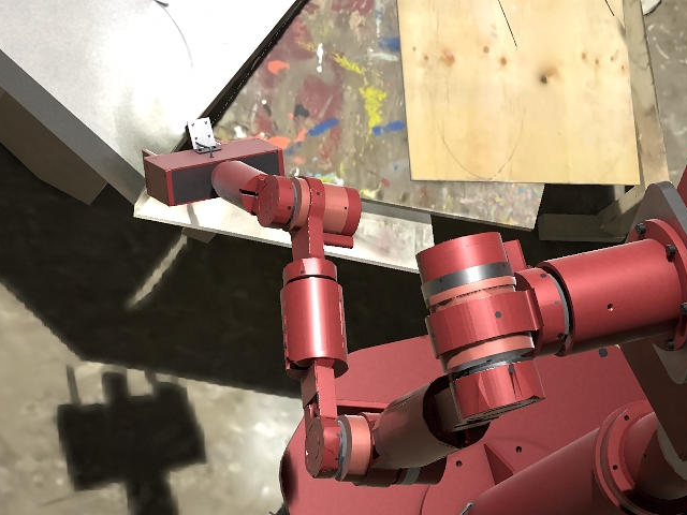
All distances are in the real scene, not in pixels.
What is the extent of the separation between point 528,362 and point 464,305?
8.2cm

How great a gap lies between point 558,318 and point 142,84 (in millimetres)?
922

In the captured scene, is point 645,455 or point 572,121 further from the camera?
point 572,121

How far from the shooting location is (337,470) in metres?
2.968

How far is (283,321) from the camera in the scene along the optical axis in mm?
3038

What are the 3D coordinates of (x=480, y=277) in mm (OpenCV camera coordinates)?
(128, 19, 2671)

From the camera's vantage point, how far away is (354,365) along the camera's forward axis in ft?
12.171

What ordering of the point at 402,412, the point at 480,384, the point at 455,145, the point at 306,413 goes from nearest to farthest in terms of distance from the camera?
the point at 480,384, the point at 402,412, the point at 306,413, the point at 455,145

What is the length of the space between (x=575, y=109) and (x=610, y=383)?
15.35 inches

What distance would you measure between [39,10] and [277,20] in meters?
0.299

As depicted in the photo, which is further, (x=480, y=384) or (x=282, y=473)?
(x=282, y=473)

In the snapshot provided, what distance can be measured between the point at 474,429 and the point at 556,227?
1.337 meters

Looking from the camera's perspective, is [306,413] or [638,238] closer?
[638,238]

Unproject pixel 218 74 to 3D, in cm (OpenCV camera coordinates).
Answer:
(-15.2, -22.3, 349.0)

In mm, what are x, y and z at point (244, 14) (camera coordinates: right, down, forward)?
(-122, -300, 3532)

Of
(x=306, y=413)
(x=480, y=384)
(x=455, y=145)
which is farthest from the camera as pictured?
(x=455, y=145)

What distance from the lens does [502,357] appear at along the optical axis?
2.714 metres

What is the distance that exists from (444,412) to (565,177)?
3.065 feet

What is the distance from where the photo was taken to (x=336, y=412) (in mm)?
2982

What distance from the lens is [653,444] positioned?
3.166 meters

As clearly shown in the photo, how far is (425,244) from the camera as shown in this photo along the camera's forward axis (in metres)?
3.596

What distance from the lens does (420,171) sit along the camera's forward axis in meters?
3.578

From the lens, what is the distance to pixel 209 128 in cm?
327.2
